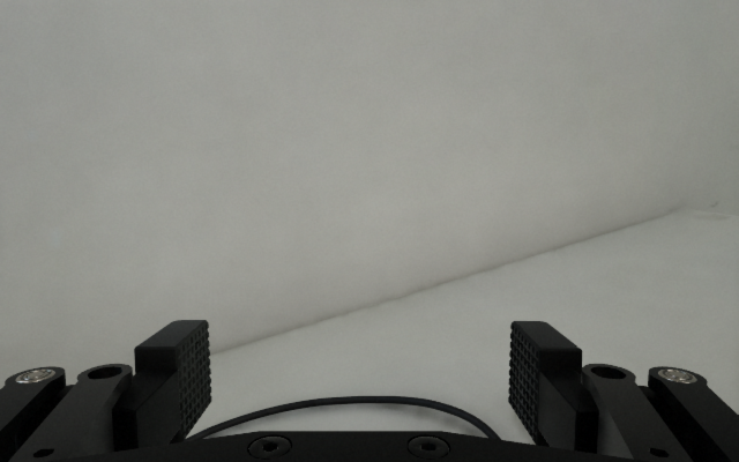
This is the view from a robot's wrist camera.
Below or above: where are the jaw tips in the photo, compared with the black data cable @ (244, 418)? above
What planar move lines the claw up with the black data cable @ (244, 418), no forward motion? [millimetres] left: 77 millimeters / down: 112 millimeters
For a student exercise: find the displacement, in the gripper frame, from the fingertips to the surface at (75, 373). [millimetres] left: 223 millimeters / down: 110 millimeters / forward: 259 millimeters
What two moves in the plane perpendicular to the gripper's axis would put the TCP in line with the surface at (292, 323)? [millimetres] left: 66 millimeters / down: 90 millimeters
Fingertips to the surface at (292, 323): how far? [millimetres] about 341 millimeters
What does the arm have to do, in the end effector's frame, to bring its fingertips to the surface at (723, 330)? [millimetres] right: 242 millimeters / down: 64 millimeters / forward: 221 millimeters
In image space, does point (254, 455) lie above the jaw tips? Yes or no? no
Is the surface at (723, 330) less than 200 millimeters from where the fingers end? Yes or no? no
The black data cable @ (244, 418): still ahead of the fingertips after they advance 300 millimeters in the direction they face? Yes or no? no
